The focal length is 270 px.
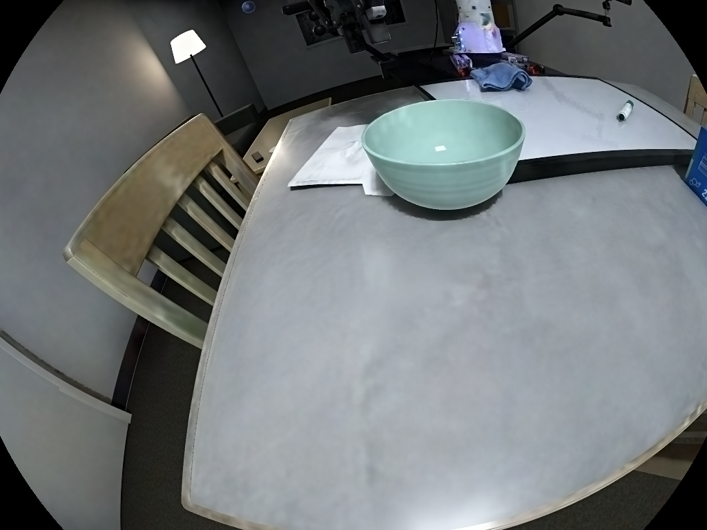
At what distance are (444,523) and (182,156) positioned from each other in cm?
57.5

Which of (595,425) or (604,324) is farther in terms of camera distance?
(604,324)

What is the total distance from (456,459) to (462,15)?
1011 mm

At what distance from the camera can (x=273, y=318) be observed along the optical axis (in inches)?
8.65

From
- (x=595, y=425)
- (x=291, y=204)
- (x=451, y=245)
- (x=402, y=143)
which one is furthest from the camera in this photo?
(x=291, y=204)

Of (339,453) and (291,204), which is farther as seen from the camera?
(291,204)

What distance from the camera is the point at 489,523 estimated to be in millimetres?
85

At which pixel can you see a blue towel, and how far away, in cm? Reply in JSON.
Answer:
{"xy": [500, 76], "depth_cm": 38.9}

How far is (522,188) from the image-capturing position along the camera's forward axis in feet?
0.776

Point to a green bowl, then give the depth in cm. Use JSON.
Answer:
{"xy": [424, 149], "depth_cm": 28.3}

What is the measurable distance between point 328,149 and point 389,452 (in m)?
0.399

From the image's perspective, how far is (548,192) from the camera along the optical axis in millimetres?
222

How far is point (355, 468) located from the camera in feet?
0.424

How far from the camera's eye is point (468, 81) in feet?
1.559

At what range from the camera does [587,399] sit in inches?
4.24

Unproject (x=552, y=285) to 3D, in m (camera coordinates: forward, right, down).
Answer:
(0.164, 0.149, 0.015)

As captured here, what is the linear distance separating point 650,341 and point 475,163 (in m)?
0.191

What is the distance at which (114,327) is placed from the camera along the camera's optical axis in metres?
1.148

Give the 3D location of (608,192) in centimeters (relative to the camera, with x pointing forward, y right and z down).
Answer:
(19.7, 28.2, -8.0)

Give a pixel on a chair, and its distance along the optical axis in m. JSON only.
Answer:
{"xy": [100, 254], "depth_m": 0.216}
